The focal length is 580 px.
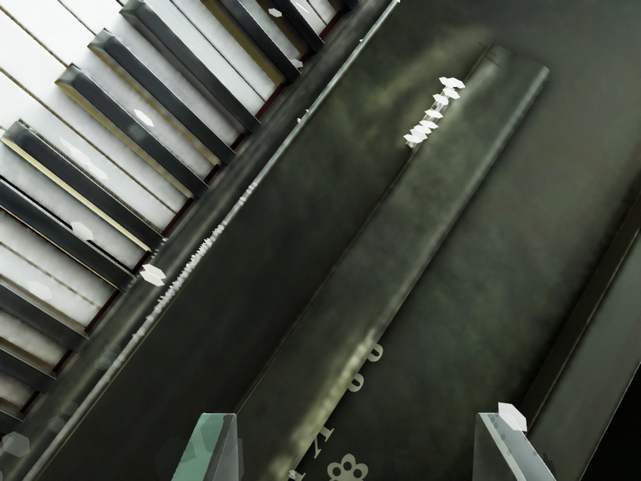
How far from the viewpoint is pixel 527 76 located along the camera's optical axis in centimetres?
29.7

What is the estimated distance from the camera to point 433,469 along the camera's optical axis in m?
0.246

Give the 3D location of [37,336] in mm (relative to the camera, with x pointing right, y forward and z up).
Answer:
(-158, 321, -54)

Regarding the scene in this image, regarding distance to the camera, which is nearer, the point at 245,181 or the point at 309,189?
the point at 309,189

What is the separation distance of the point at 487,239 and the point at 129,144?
208mm

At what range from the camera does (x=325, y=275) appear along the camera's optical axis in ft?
0.903

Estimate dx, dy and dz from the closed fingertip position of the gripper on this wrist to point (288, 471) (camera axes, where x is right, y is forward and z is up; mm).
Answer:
(-21, 117, -51)

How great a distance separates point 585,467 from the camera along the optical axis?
7.76 inches

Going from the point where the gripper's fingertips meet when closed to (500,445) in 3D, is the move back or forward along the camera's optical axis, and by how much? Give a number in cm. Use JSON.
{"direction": "back", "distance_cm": 1.9}

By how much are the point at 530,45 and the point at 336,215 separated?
5.68 inches

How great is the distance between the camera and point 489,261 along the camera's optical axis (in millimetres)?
275

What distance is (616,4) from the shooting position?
0.319 m

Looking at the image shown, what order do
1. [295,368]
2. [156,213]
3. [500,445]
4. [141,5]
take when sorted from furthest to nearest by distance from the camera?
[156,213]
[141,5]
[295,368]
[500,445]

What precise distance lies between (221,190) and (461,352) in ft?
0.556

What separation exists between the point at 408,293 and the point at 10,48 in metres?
0.237

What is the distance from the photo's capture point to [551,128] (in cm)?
29.6

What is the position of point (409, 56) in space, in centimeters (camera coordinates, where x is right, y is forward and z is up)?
(4.9, 31.9, 10.2)

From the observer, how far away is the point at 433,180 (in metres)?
0.282

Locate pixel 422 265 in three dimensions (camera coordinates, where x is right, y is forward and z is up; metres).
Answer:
(0.048, 0.268, -0.012)

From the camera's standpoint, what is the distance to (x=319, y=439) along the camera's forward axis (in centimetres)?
25.4

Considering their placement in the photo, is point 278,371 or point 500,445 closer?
point 500,445

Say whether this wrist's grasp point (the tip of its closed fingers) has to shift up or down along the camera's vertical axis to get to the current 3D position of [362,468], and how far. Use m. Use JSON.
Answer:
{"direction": "down", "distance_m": 0.052}

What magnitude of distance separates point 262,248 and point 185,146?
105mm

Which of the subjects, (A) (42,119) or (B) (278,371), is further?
(A) (42,119)

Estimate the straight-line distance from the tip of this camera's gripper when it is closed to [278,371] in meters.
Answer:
0.134

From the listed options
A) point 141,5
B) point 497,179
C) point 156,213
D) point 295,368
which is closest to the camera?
point 295,368

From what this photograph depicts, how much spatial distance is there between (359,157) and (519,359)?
12.6 cm
